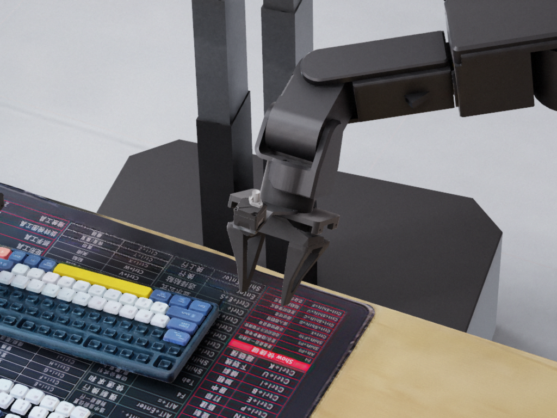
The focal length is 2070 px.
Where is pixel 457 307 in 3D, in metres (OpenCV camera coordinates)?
(0.260, 0.143, 3.005)

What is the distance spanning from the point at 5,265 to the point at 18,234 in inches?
3.09

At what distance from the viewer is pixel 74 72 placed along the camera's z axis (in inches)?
150.50

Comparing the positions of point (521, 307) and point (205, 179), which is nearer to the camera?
point (205, 179)

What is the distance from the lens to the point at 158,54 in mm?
3860

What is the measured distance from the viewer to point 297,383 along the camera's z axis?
2.20 meters

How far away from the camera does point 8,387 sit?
2191 millimetres

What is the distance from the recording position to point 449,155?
3628 mm

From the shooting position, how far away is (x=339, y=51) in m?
2.11

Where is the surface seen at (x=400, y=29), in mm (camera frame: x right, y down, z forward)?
(229, -338, 3903)

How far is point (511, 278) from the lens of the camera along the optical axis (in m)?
3.40

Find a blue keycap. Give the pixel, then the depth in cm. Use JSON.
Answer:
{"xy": [174, 324], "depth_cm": 223.7}

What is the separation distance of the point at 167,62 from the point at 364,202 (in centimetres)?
78.7

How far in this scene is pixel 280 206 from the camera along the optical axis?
6.889 ft

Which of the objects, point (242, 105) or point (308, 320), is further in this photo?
point (242, 105)

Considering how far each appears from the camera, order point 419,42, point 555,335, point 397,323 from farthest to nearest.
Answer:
point 555,335 → point 397,323 → point 419,42

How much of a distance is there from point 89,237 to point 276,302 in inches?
9.52

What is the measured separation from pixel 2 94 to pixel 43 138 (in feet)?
0.49
